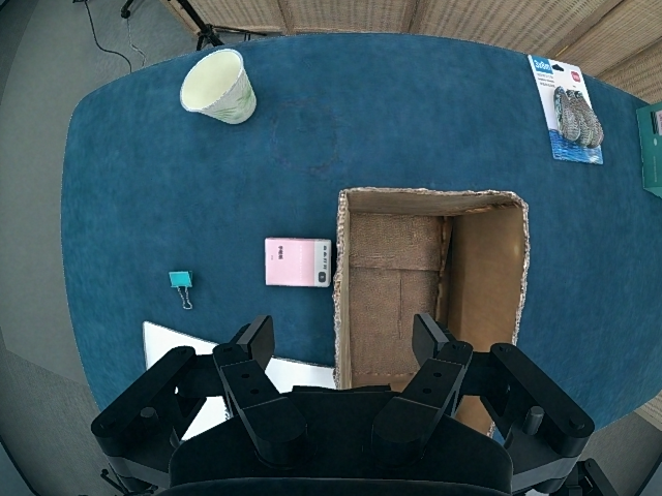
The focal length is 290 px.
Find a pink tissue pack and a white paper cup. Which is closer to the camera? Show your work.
Pink tissue pack: pixel (308, 266), depth ≈ 31.7 cm
White paper cup: pixel (235, 101), depth ≈ 27.5 cm
Comparison: 27.5 < 31.7
Closer: white paper cup
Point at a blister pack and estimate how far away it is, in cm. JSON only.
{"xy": [567, 120], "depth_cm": 28.5}
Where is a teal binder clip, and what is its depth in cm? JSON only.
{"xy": [179, 279], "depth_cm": 33.9}
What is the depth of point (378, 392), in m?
0.079
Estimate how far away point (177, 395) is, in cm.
9.7
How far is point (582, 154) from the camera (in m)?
0.304
